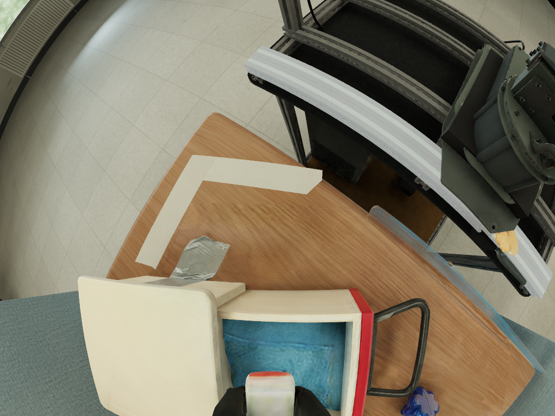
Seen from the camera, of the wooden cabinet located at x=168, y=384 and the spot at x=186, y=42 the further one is the spot at x=186, y=42.
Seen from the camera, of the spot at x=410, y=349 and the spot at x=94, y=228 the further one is the spot at x=94, y=228.
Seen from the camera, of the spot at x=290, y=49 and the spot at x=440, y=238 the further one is the spot at x=440, y=238.
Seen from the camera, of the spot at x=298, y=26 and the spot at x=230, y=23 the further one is the spot at x=230, y=23.
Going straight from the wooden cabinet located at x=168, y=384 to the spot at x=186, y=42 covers 158.6 cm.
